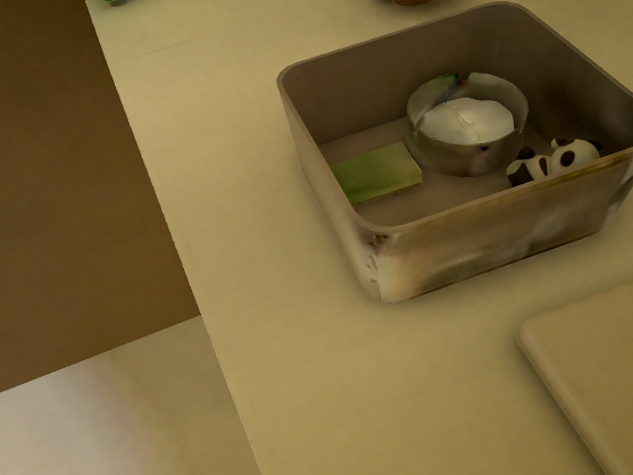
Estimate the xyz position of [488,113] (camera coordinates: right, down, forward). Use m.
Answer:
(0.125, -0.091, 0.475)

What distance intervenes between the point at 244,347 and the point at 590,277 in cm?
21.0

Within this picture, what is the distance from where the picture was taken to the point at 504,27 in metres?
0.469

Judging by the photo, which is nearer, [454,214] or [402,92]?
[454,214]

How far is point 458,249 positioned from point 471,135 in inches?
5.07

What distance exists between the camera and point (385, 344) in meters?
0.371

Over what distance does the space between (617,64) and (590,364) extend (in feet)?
0.964

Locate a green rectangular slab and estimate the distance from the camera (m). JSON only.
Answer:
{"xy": [357, 183], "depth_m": 0.450}

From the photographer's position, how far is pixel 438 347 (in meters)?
0.367

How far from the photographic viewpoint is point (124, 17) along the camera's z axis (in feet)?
2.153

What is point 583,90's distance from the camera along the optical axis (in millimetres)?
416

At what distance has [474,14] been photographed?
463mm

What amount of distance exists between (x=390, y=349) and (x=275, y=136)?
0.693 ft

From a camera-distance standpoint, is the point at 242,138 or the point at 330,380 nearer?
the point at 330,380

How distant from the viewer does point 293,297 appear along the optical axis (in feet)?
1.311

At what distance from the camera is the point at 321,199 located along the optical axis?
0.430m

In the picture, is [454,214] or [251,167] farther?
[251,167]

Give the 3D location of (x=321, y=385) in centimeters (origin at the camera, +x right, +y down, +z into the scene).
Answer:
(0.2, 8.3, 35.7)
